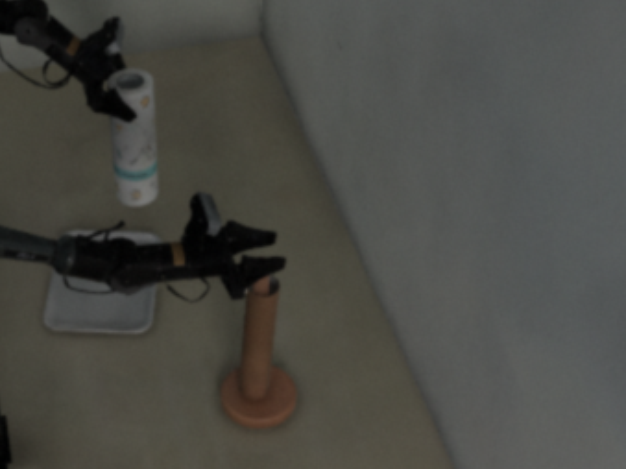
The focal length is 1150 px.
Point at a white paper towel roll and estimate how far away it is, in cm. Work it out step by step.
Pixel: (139, 141)
Edges: (129, 68), (139, 206)
Size in pixels = sqrt((139 - 129)**2 + (206 - 68)**2) = 138 px
Actual size ~ 25.8 cm
Distance = focal length * actual size / size in pixels = 1150 * 25.8 / 138 = 215.0 cm
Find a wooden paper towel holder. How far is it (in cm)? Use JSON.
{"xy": [239, 410], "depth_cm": 190.7}
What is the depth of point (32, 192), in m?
2.305
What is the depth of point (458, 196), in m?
1.637
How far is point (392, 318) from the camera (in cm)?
203.6
